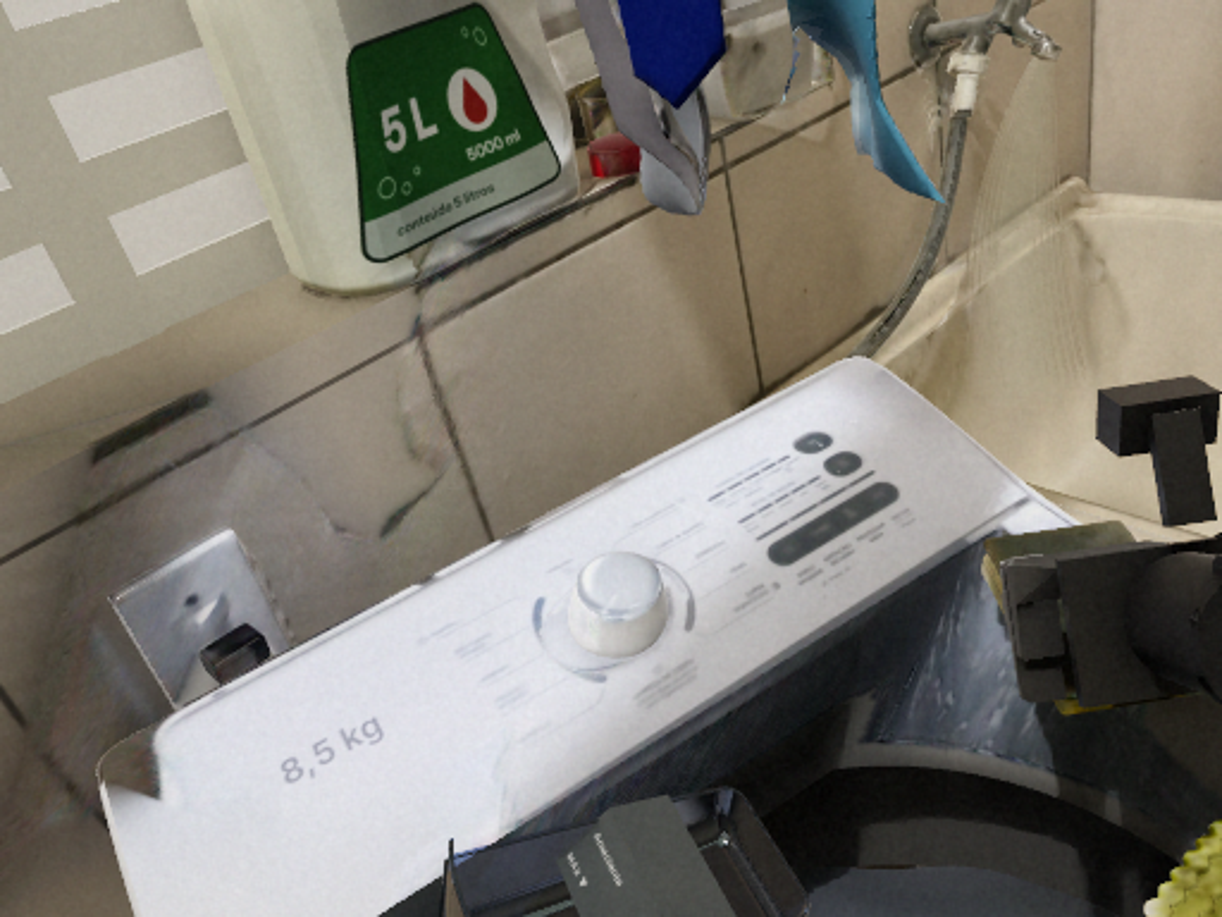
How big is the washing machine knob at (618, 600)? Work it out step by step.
Actual size: about 6.2 cm
Opposite edges: (618, 552), (618, 658)
Size in pixels = 658 - 552 = 106 px
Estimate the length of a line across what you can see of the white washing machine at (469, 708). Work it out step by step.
Actual size: about 55.6 cm
Opposite edges: (126, 892), (975, 439)
Size in pixels = sqrt((975 - 126)^2 + (892 - 439)^2) = 962 px
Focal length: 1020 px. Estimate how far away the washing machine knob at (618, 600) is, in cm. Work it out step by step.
Distance = focal length * actual size / size in pixels = 1020 * 6.2 / 106 = 59.7 cm
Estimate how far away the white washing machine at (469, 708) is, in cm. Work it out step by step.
Distance = focal length * actual size / size in pixels = 1020 * 55.6 / 962 = 59.0 cm
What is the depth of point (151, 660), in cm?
59.6
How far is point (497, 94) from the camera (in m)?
0.67
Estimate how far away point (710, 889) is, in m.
0.42
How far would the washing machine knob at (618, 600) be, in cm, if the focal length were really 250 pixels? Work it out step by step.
Distance = focal length * actual size / size in pixels = 250 * 6.2 / 106 = 14.6 cm
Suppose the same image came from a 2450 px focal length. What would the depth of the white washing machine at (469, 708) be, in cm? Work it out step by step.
Distance = focal length * actual size / size in pixels = 2450 * 55.6 / 962 = 141.6 cm
